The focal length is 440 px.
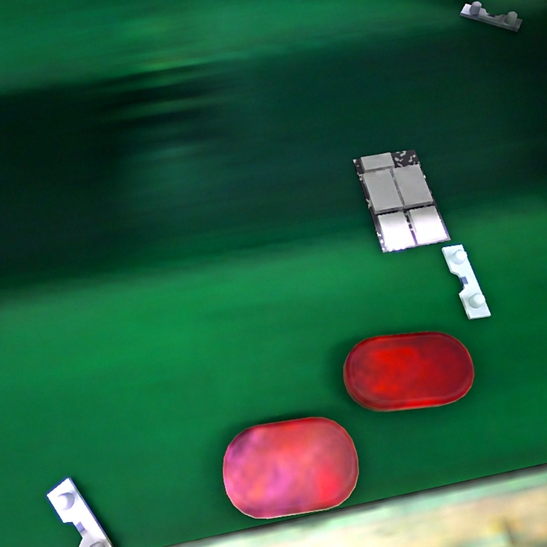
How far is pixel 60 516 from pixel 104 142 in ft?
0.677

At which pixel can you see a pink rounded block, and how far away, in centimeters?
[328,473], 18.4 centimeters

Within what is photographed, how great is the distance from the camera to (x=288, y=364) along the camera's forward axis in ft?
0.708

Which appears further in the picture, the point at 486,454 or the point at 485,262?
the point at 485,262

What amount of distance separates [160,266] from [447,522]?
0.183 metres

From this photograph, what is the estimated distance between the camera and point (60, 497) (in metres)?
0.186

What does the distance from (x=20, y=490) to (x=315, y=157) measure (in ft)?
0.752

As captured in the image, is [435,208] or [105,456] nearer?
[105,456]

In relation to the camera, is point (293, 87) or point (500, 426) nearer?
point (500, 426)

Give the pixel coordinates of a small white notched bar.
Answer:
(481,310)

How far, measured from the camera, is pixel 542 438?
200 mm

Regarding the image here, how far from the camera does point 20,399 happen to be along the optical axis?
0.696ft

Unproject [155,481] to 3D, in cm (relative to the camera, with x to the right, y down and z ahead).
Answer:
(-5.3, 9.3, 19.6)

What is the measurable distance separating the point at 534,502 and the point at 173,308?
0.188 metres

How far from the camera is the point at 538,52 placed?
29.7 centimetres

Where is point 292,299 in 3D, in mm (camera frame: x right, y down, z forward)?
(10, 14, 229)

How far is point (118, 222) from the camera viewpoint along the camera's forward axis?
0.251 meters

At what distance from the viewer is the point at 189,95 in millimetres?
288

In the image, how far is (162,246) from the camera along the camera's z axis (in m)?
0.244
